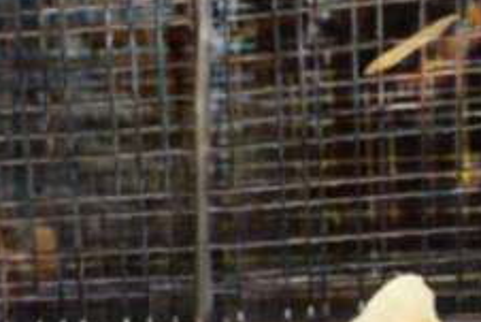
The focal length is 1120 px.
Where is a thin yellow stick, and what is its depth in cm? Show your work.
Pixel: (439, 30)
Opposite edges: (364, 74), (459, 15)
Apparent span = √((459 − 364)² + (74 − 15)²) = 112 px
Real span ≈ 2.8 cm
Distance from the camera = focal length × real span / apparent span = 1120 × 2.8 / 112 = 28.0 cm
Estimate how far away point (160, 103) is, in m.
0.288
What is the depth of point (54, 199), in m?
0.277
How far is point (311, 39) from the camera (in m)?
0.287
